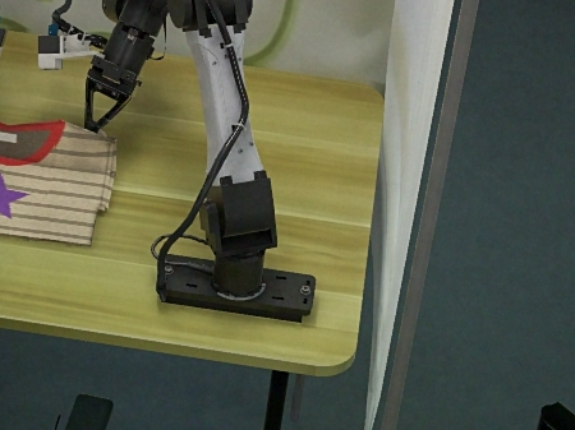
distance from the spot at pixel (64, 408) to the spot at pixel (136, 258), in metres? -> 0.88
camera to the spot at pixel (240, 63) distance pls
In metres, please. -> 3.00
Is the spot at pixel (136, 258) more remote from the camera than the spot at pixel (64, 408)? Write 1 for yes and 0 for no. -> 0
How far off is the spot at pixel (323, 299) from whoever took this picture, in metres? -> 3.12
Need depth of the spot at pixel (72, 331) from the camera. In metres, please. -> 3.03
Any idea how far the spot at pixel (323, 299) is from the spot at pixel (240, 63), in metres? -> 0.33
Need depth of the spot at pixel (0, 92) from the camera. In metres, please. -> 3.38
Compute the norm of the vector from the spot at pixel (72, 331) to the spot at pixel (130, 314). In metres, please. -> 0.08
